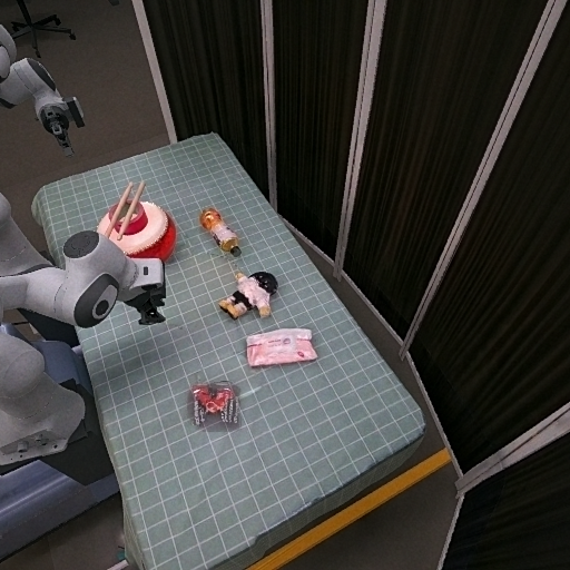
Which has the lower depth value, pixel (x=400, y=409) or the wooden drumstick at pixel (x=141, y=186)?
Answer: The closer one is pixel (x=400, y=409).
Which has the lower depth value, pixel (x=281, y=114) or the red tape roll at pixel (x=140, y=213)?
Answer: The closer one is the red tape roll at pixel (x=140, y=213).
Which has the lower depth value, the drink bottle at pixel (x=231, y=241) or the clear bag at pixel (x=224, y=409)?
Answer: The closer one is the clear bag.
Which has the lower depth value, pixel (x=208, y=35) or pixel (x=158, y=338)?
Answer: The closer one is pixel (x=158, y=338).
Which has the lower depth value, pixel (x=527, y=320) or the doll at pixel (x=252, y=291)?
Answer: The closer one is pixel (x=527, y=320).
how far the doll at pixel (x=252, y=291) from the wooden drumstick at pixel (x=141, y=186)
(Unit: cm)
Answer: About 47 centimeters, straight-line.
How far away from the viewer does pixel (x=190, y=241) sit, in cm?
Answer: Roughly 147 centimeters from the viewpoint.
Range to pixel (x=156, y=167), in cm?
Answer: I'd say 169 centimeters.
